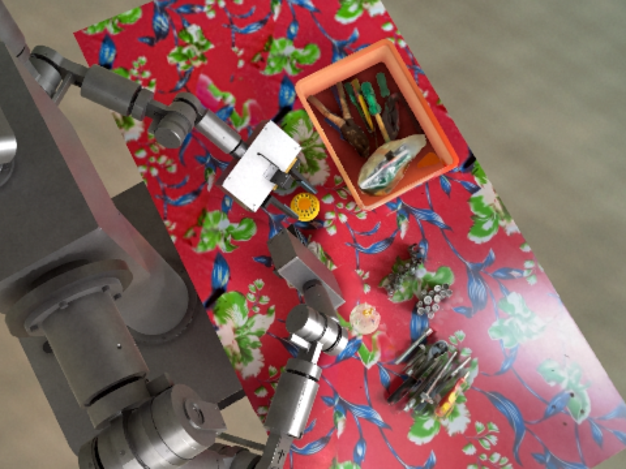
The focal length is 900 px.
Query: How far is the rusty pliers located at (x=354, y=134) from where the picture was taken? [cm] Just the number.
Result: 173
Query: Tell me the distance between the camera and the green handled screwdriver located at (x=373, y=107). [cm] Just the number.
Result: 174
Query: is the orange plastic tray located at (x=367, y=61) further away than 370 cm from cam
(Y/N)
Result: N
